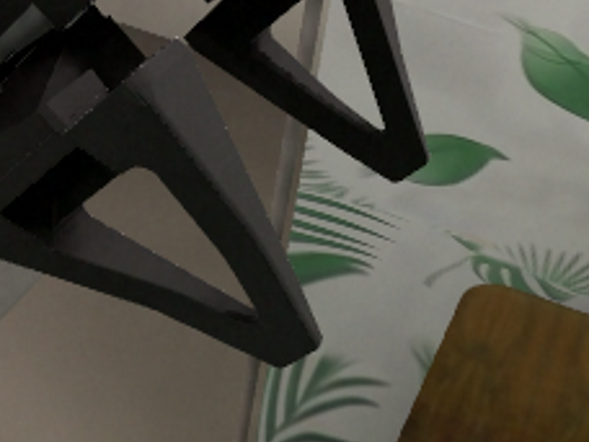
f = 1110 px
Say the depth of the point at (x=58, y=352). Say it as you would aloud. Two hundred three centimetres
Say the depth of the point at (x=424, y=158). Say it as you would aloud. Thirty-three centimetres
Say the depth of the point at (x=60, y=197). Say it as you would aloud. Twenty-four centimetres
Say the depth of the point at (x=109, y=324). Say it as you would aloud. Two hundred eleven centimetres
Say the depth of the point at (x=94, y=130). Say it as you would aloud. Twenty-two centimetres
